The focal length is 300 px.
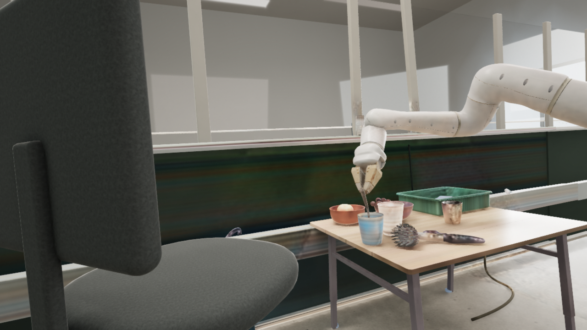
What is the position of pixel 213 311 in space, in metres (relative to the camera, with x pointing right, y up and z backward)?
(-0.126, -0.231, -0.475)

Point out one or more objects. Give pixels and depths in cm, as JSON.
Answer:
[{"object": "blue cup", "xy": [373, 232], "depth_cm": 92.5}, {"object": "dark brush", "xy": [406, 236], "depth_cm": 91.7}]

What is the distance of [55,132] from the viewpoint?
0.405 m

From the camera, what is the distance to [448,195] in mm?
1551

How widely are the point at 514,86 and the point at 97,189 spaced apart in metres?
1.084

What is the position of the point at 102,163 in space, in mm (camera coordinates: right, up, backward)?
(-228, 2, -360)

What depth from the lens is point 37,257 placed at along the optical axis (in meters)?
0.423

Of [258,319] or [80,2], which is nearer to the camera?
[80,2]

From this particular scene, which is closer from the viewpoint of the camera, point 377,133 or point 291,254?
point 291,254

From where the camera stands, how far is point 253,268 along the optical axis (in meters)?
0.636

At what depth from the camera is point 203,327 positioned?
45.4 centimetres

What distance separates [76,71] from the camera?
1.219 ft

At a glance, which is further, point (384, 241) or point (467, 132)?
point (467, 132)

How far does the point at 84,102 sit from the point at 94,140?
49mm

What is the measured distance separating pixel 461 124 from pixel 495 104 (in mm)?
113

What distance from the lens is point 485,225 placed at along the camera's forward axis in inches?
42.54

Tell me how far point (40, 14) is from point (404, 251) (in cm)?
92.0

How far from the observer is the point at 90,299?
1.774 feet
